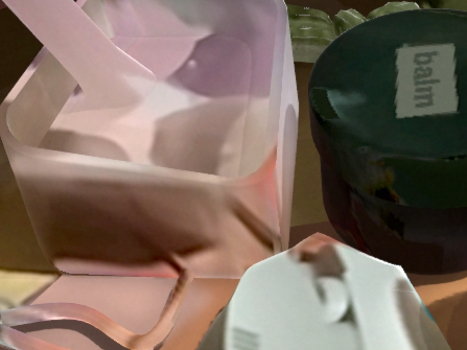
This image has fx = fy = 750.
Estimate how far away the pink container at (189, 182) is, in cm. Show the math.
Physical span ≈ 9.6 cm
Edge pixels: (6, 96), (297, 101)
Span in pixels = √((297 - 6)² + (101 - 96)²) = 291 px
Depth = focal length × physical span / span in pixels = 750 × 9.6 / 291 = 24.7 cm
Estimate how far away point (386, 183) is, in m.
0.220
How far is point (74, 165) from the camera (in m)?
0.223
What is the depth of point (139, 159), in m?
0.251
